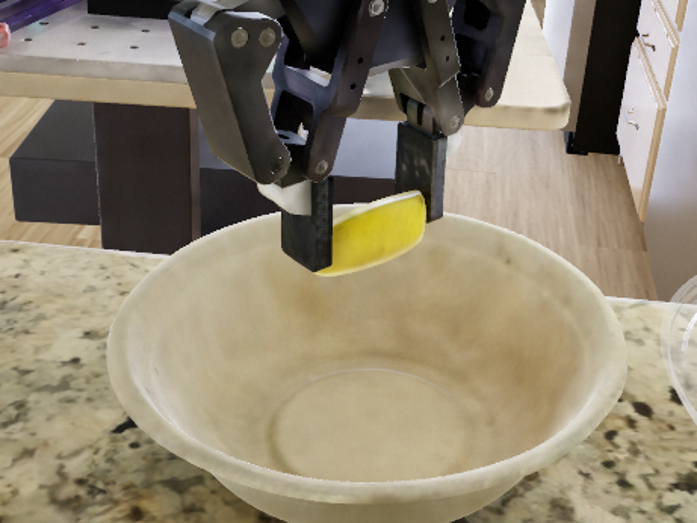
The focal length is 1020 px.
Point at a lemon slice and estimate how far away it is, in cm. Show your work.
Pixel: (399, 224)
Opposite edges: (359, 207), (378, 264)
Size in the image = sqrt((378 - 359)^2 + (264 - 207)^2) = 60 px
Actual size ≈ 2.4 cm
Distance from the camera = focal length * actual size / size in the image = 1020 * 2.4 / 60 = 40.8 cm
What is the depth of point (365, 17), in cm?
32.6
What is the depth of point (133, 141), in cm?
87.1
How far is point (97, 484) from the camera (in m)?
0.40
